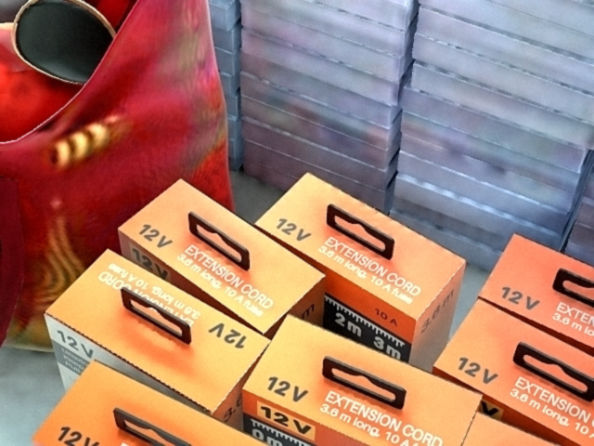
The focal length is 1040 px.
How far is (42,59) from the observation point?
2.037 ft

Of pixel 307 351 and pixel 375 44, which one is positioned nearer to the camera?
pixel 307 351

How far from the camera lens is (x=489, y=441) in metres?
0.483

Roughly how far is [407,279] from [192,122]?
0.610 feet

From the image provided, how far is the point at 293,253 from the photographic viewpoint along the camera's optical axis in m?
0.555

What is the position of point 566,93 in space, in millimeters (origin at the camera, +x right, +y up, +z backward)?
(160, 77, -619)

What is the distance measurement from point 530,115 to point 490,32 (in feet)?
0.200

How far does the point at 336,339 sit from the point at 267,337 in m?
0.036

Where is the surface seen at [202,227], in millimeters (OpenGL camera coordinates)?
(-49, -2, -548)

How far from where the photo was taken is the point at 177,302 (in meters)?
0.531

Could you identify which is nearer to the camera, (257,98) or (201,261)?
(201,261)

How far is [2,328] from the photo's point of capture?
63.6cm

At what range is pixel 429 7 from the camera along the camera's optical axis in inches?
24.77

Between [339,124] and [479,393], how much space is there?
280 mm

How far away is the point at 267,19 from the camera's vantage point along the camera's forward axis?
2.280 feet

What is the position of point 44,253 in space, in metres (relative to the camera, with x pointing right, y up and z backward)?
(-0.148, -0.018, -0.610)

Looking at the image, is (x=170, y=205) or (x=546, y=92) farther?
(x=546, y=92)

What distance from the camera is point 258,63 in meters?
0.730

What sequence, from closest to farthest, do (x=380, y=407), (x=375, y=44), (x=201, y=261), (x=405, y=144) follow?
1. (x=380, y=407)
2. (x=201, y=261)
3. (x=375, y=44)
4. (x=405, y=144)

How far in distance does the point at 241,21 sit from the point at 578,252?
0.276 meters

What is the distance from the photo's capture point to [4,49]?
640 millimetres

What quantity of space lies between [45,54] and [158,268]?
0.160 m

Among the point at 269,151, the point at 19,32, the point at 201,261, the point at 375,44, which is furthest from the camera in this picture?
the point at 269,151
